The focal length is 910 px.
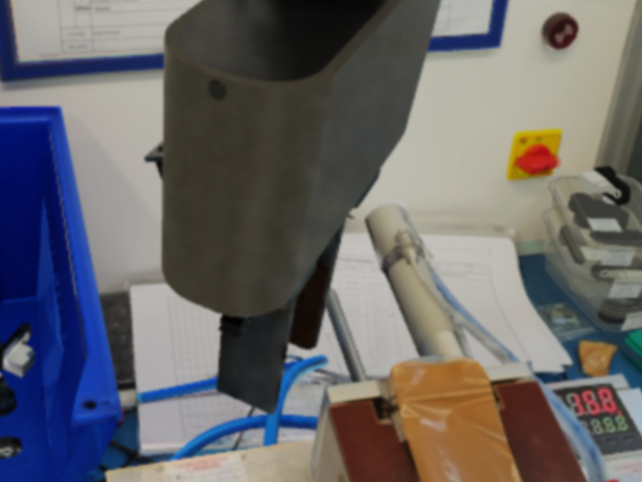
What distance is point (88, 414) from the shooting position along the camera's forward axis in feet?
1.627

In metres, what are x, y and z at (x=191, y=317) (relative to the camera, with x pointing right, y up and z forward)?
(-0.124, -0.074, 0.863)

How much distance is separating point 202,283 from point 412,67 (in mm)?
119

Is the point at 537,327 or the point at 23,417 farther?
the point at 537,327

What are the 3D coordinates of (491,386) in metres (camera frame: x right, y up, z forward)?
(0.082, -0.070, 0.445)

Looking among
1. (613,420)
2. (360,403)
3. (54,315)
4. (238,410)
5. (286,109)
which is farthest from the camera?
(238,410)

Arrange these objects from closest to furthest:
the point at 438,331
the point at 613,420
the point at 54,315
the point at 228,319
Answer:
the point at 228,319, the point at 438,331, the point at 613,420, the point at 54,315

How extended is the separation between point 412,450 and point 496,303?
0.507 metres

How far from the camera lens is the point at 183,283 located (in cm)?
27.6

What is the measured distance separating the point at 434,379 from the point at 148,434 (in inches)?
14.26

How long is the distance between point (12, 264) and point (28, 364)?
4.24 inches

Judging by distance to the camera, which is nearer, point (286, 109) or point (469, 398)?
point (286, 109)

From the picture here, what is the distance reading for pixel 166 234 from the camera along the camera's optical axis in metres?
0.273

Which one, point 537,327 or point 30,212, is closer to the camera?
point 30,212

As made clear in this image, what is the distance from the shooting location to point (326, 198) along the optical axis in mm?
281

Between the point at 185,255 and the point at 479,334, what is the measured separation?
0.271 metres

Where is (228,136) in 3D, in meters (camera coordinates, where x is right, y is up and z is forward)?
(-0.024, 0.027, 0.237)

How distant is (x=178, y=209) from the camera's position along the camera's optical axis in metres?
0.260

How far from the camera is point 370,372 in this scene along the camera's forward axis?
790 mm

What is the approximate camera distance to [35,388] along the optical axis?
0.744 metres

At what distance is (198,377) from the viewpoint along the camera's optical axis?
0.792m

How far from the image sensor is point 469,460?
0.416 meters

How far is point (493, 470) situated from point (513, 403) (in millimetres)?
44
